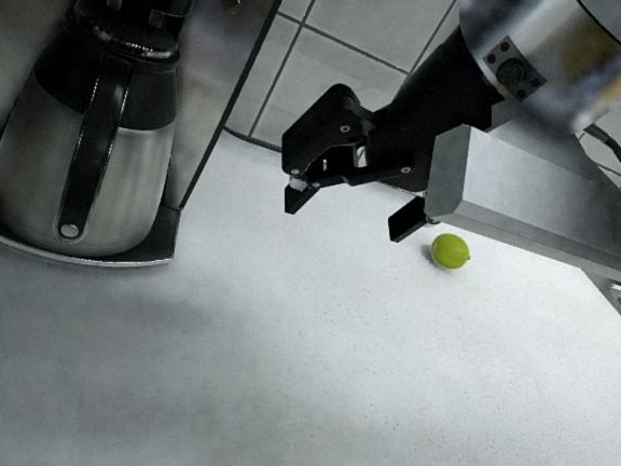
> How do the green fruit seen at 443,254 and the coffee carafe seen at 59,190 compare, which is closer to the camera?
The coffee carafe
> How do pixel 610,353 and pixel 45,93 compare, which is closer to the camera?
Pixel 45,93
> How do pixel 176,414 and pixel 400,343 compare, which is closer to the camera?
Pixel 176,414
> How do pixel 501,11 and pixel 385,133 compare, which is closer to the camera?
Pixel 501,11
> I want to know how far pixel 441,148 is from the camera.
207 mm
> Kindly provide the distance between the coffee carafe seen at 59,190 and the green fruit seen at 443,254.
565 mm
